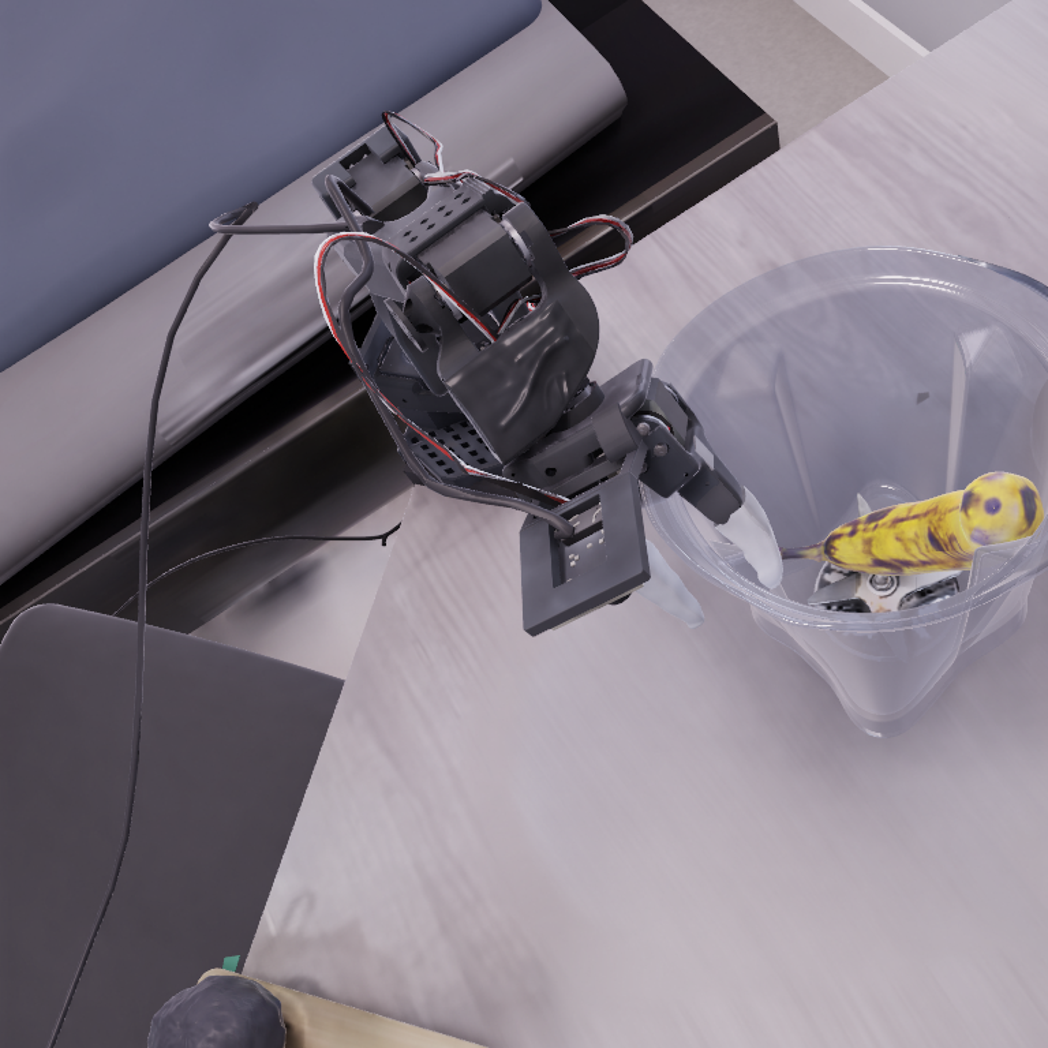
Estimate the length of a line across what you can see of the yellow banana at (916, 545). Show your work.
Real span ≈ 3.6 cm
Opposite edges: (902, 503), (925, 572)
Apparent span = √((925 − 902)² + (572 − 503)²) = 73 px
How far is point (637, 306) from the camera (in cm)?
79.6
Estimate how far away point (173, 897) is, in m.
0.943
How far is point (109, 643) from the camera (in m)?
1.089
